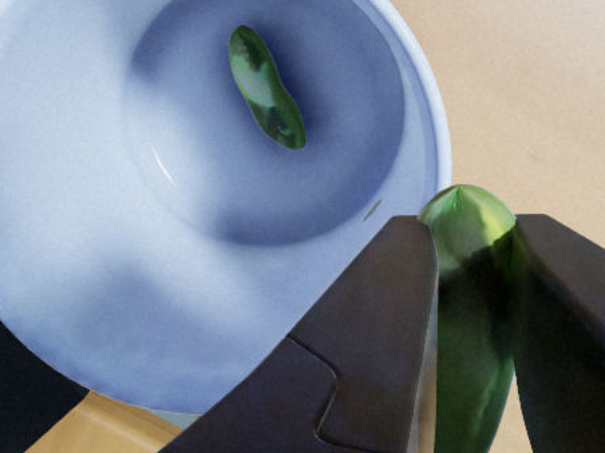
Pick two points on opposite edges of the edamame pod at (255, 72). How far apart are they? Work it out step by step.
Actual size ≈ 3.7 cm
Edges: (234, 30), (294, 149)
Size in pixels = √((294 - 234)² + (149 - 30)²) = 133 px
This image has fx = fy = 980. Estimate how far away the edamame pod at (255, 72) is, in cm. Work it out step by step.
Depth = focal length × actual size / size in pixels = 980 × 3.7 / 133 = 27.3 cm
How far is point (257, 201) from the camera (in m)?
0.288
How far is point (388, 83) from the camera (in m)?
0.279
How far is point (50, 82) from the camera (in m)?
0.211
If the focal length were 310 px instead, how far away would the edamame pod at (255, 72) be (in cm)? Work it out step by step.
Depth = focal length × actual size / size in pixels = 310 × 3.7 / 133 = 8.6 cm
